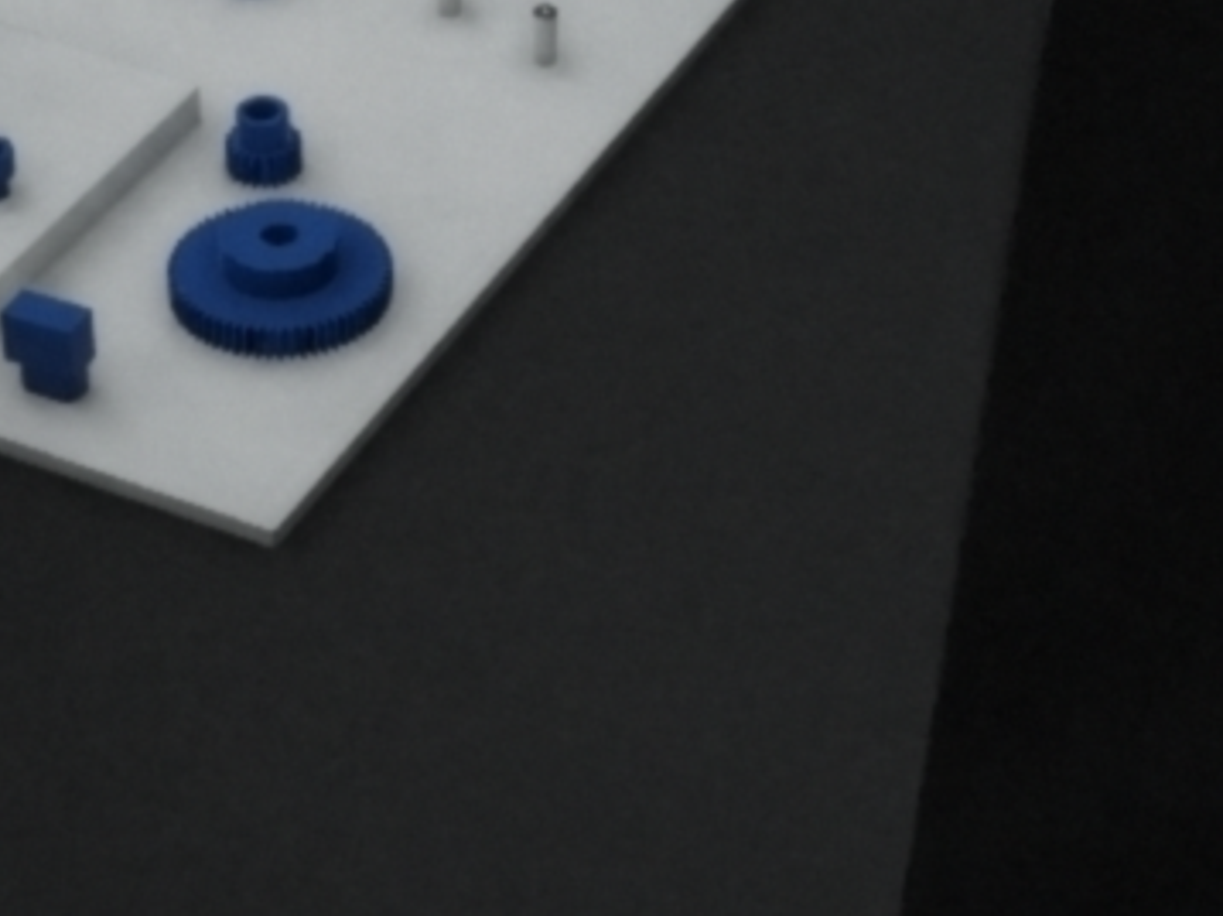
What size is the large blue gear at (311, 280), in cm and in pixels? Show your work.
Actual size ≈ 6.2 cm
Edges: (168, 280), (392, 280)
Apparent size = 392 − 168 = 224 px
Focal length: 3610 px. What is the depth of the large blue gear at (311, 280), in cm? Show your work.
Depth = focal length × actual size / apparent size = 3610 × 6.2 / 224 = 99.9 cm
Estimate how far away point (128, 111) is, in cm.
105.6
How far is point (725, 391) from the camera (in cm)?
99.9
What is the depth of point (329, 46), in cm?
111.4
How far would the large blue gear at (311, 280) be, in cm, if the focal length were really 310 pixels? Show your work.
Depth = focal length × actual size / apparent size = 310 × 6.2 / 224 = 8.6 cm
